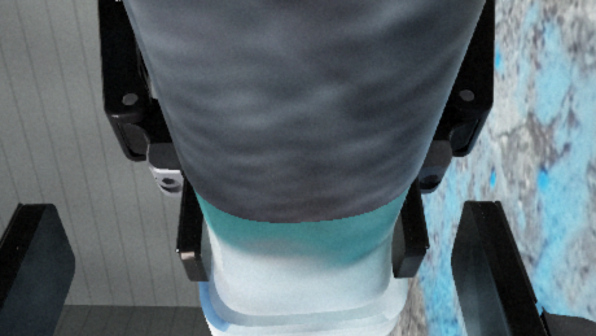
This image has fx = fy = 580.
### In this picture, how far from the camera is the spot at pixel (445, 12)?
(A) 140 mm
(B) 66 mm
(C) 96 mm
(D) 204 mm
B

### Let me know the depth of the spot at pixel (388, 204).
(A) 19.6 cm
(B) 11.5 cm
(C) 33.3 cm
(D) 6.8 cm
B

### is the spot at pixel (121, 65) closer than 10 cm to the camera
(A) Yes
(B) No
B

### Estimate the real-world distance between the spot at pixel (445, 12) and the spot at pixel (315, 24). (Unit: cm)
1.5 cm.

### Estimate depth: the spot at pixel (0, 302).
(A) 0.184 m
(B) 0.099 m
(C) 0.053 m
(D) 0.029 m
B

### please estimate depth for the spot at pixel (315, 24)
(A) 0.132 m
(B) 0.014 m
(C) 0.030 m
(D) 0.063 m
D

